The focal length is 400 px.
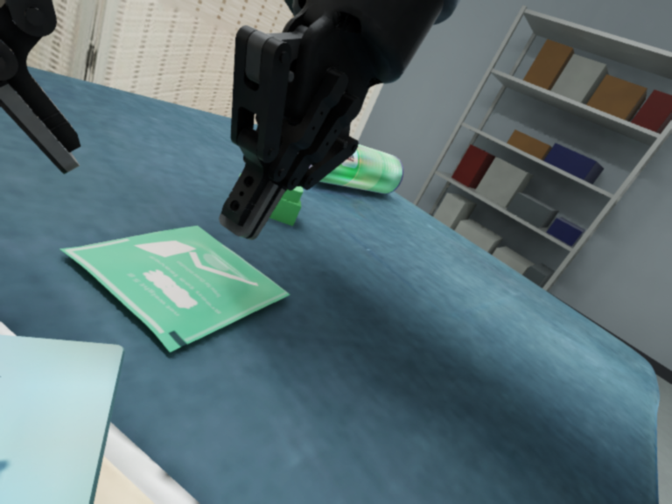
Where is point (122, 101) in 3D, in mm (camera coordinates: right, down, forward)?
(-277, -196, 517)

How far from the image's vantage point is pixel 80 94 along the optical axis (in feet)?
1.530

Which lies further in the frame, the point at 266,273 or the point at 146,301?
the point at 266,273

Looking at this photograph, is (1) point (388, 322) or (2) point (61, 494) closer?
(2) point (61, 494)

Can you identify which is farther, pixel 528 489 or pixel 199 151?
pixel 199 151

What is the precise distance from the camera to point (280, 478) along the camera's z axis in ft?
0.535

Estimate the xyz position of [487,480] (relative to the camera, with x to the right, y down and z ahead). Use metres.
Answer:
(0.081, 0.122, 0.211)

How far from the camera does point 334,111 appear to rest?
0.237m

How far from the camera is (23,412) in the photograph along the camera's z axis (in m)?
0.073

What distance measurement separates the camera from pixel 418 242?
21.04 inches

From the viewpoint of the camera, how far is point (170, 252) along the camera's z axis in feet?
0.830

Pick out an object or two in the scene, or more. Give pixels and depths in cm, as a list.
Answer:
- green flat packet [167, 290]: 22.2 cm

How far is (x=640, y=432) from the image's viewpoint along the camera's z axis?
1.096ft

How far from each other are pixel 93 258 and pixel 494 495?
0.248 m

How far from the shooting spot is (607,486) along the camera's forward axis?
0.251 meters

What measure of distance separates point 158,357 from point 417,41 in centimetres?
21.4

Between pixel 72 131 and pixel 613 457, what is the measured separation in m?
0.380

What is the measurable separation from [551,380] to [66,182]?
42.1 cm
